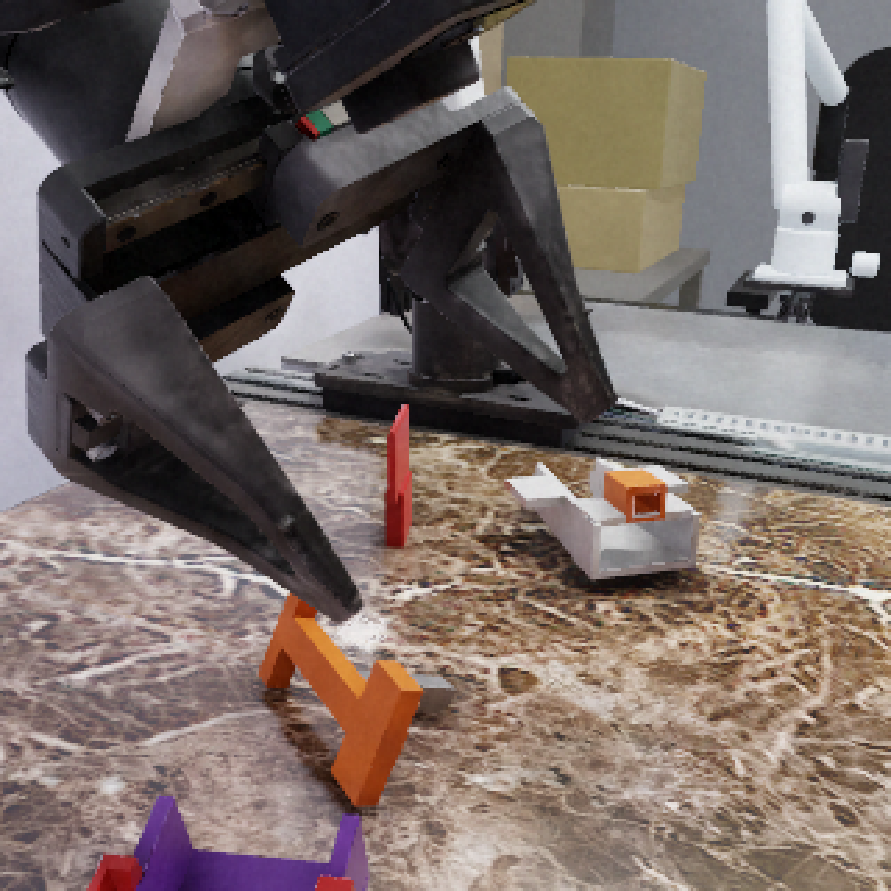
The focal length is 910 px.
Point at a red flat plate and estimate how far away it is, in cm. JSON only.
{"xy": [399, 502], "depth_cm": 43.0}
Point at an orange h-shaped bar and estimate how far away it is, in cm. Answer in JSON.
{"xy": [377, 714], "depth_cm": 27.0}
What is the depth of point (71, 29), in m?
0.199
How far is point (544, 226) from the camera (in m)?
0.231
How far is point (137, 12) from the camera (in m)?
0.201
